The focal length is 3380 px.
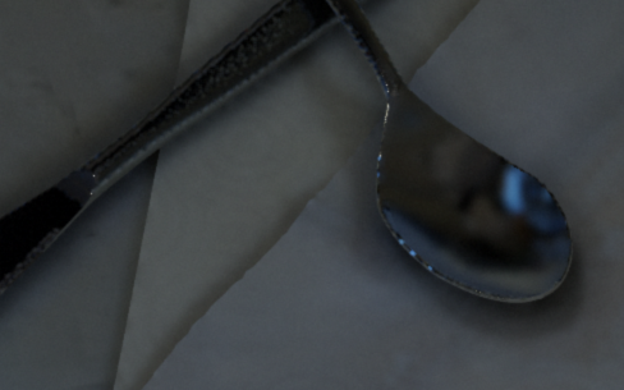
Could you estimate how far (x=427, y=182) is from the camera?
0.818 m

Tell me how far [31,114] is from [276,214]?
67mm

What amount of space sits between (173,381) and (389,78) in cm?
9.8

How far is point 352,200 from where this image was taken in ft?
2.682

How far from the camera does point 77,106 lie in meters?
0.832

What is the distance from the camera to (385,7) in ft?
2.817

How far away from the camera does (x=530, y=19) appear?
2.805ft

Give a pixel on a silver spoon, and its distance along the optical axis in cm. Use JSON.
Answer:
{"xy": [444, 196], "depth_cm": 81.7}

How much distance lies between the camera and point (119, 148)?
81.4 centimetres

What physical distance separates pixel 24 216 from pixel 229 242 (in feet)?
0.161

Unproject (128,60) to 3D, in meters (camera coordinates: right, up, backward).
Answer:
(-0.046, 0.033, -0.843)

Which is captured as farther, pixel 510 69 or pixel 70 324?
pixel 510 69

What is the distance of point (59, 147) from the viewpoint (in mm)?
824

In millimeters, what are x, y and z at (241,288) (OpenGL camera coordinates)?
(-17, -22, -796)

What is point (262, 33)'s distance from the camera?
841mm

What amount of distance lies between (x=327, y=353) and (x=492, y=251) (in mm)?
48
